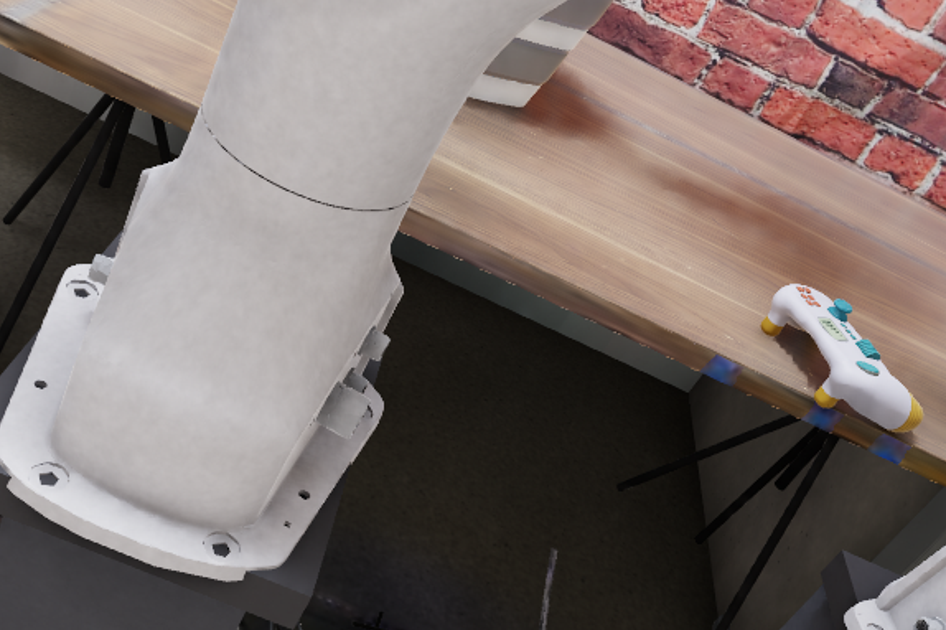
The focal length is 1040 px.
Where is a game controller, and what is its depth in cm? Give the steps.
Pixel: (872, 398)
Endpoints: (783, 287), (892, 431)
Size in pixels = √((892 − 783)² + (431 − 287)²) = 181 px
Physical size ≈ 15.5 cm
Distance = focal length × physical size / size in pixels = 1040 × 15.5 / 181 = 89.1 cm
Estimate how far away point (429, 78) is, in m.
0.440
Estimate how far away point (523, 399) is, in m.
2.286
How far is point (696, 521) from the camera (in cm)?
221.3
